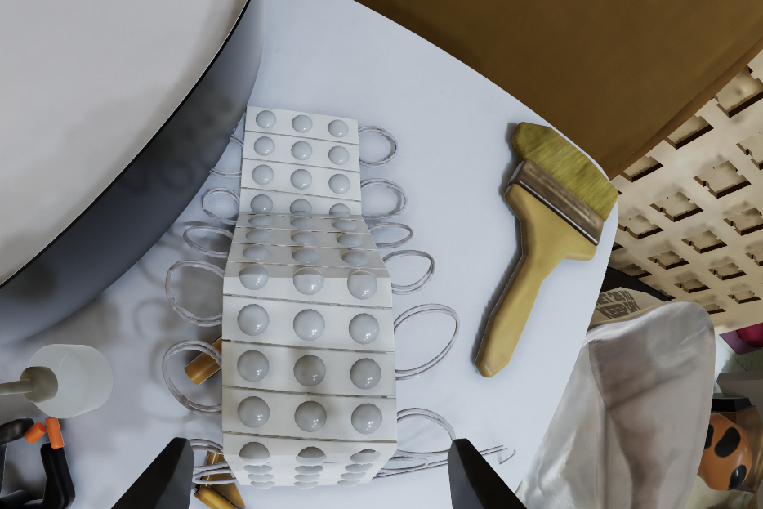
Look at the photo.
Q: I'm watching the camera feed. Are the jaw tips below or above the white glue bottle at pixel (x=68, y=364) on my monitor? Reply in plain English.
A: The jaw tips appear below the white glue bottle at pixel (x=68, y=364) in the camera image.
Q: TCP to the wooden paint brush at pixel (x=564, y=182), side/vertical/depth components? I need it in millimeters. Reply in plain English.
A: To get to the wooden paint brush: 184 mm right, 12 mm up and 205 mm forward.
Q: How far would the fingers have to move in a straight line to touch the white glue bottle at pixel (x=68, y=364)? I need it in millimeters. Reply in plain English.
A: Distance is 149 mm.
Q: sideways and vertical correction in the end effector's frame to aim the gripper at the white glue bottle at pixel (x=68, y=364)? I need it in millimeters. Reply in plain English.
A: Aligning the claw with the white glue bottle at pixel (x=68, y=364) in the gripper frame takes 131 mm left and 35 mm down.
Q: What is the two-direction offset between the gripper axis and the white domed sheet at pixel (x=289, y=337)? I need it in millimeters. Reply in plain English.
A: The sideways and vertical offset from the gripper's axis to the white domed sheet at pixel (x=289, y=337) is 15 mm left and 17 mm down.
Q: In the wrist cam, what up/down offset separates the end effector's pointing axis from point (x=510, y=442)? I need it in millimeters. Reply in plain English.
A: I'd say 133 mm down.
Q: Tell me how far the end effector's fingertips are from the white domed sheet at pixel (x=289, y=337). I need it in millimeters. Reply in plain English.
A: Looks like 75 mm.
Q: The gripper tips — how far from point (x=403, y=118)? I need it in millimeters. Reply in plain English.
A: approx 244 mm
